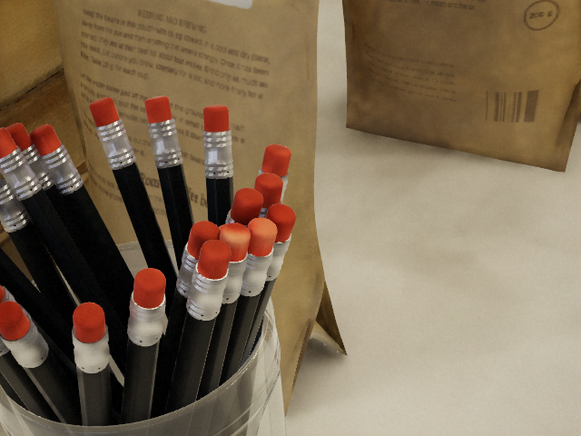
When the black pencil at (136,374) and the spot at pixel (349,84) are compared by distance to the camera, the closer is the black pencil at (136,374).
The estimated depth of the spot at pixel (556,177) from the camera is 60.1 centimeters.
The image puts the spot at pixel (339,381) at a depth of 49.9 centimeters.
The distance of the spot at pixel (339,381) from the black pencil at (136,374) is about 22.3 centimeters.
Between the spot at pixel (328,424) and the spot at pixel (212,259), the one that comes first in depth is the spot at pixel (212,259).
